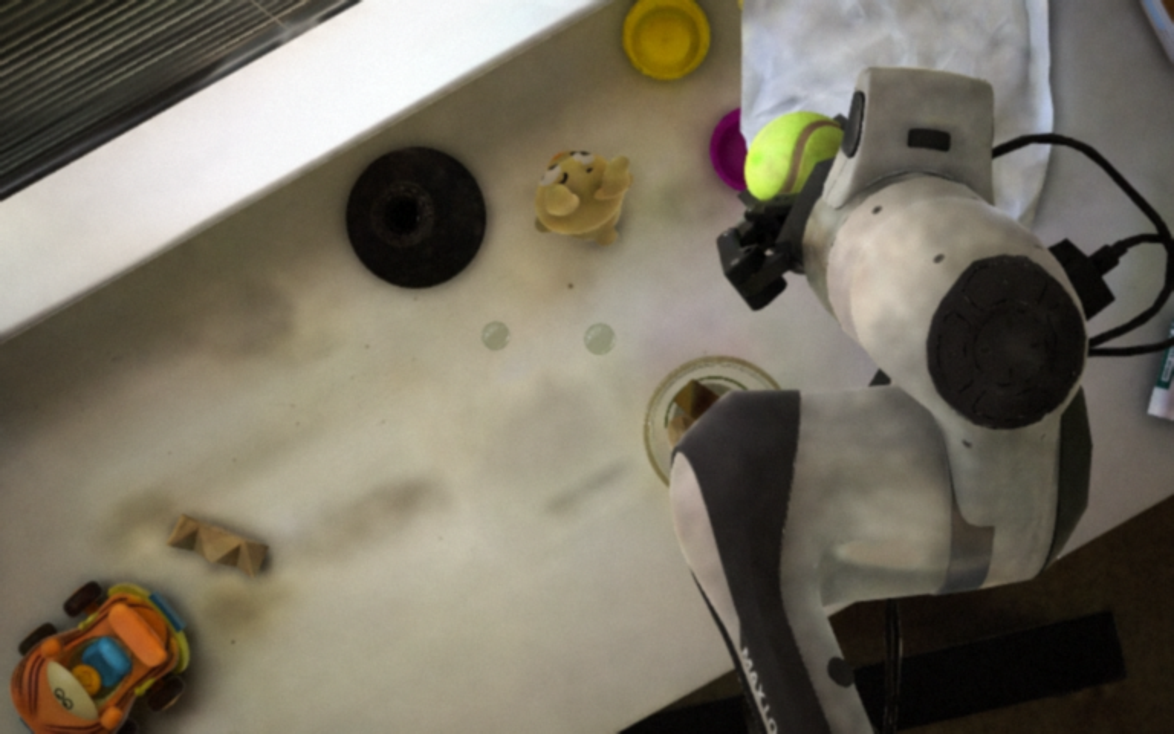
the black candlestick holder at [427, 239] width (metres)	0.10
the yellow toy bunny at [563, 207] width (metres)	0.06
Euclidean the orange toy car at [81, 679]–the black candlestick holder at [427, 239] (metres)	0.37
